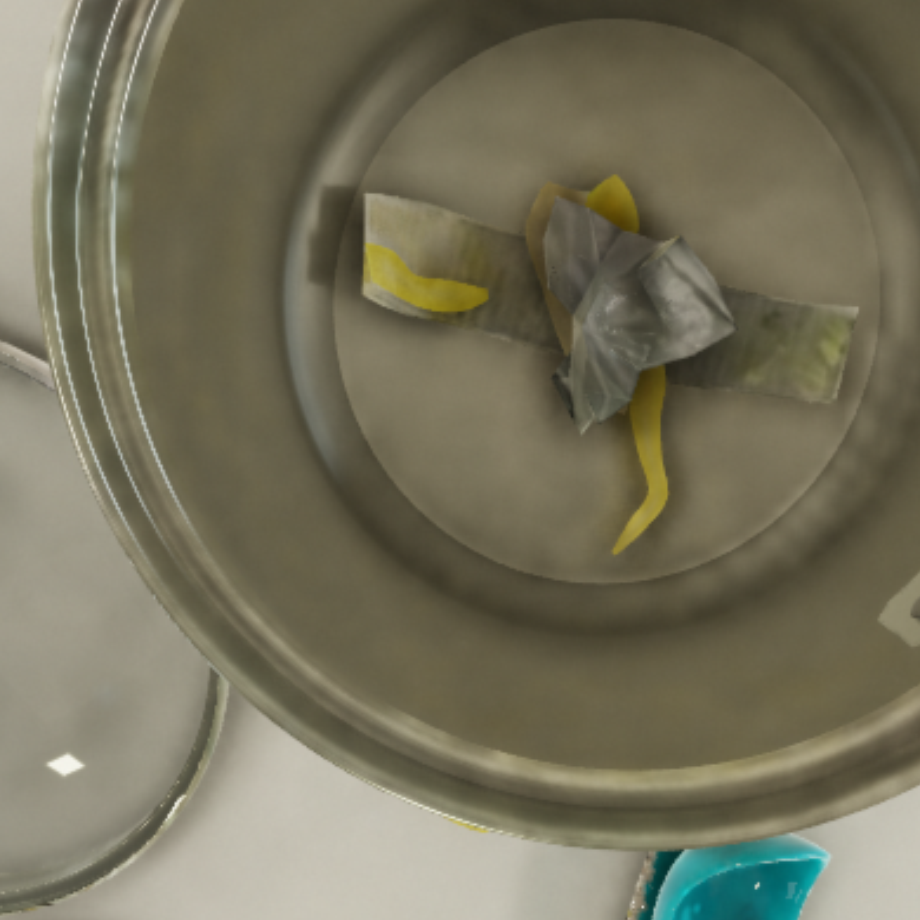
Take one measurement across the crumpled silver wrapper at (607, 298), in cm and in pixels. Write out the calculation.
Actual size: about 4.3 cm
Edges: (550, 214), (655, 367)
Size in the image = sqrt((655 - 550)^2 + (367 - 214)^2) = 186 px
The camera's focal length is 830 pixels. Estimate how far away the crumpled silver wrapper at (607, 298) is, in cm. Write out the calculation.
Distance = focal length * actual size / size in the image = 830 * 4.3 / 186 = 19.2 cm
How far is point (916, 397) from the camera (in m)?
0.206
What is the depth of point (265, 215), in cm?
18.4
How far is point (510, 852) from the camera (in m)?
0.247
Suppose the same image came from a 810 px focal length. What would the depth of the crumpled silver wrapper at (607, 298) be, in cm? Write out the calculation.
Distance = focal length * actual size / size in the image = 810 * 4.3 / 186 = 18.7 cm
